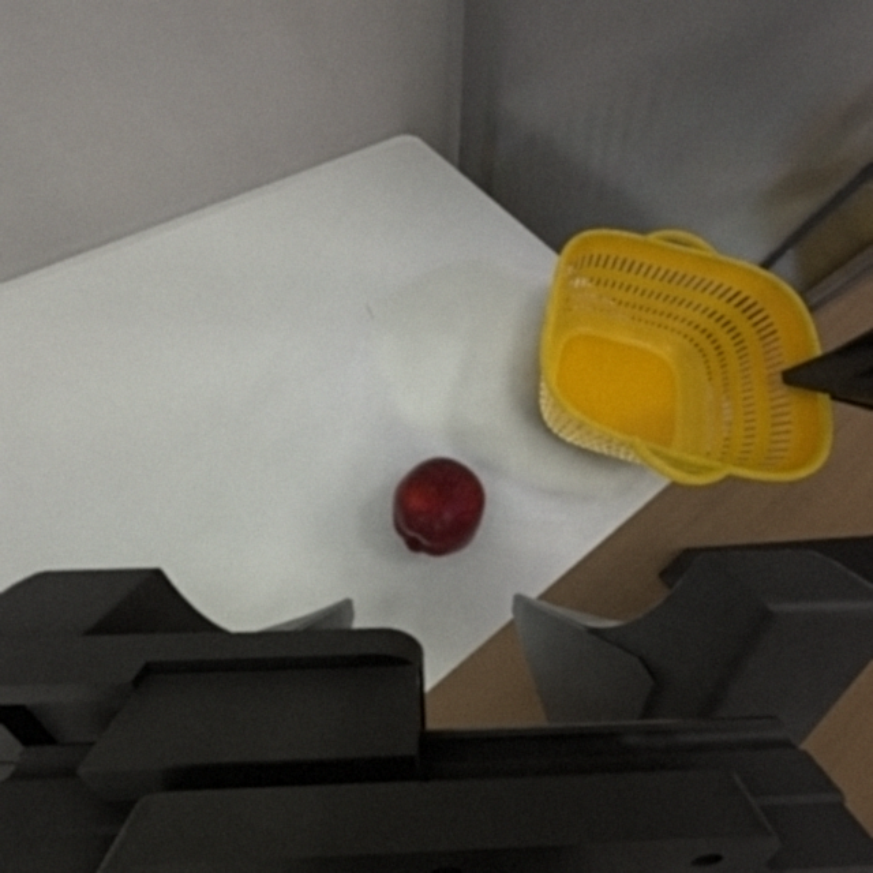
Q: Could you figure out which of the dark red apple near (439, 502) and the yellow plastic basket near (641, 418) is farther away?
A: the yellow plastic basket
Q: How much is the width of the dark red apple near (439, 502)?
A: around 7 centimeters
